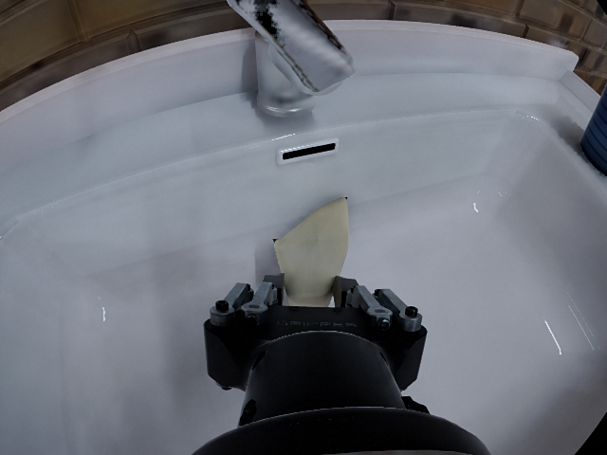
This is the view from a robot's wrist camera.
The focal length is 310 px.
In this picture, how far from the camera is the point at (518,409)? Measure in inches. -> 8.8
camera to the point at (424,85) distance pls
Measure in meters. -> 0.276
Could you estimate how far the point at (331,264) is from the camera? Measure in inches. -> 8.7
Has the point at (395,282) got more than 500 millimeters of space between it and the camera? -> no
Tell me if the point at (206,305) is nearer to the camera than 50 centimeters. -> yes
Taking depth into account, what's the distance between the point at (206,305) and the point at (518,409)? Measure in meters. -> 0.339
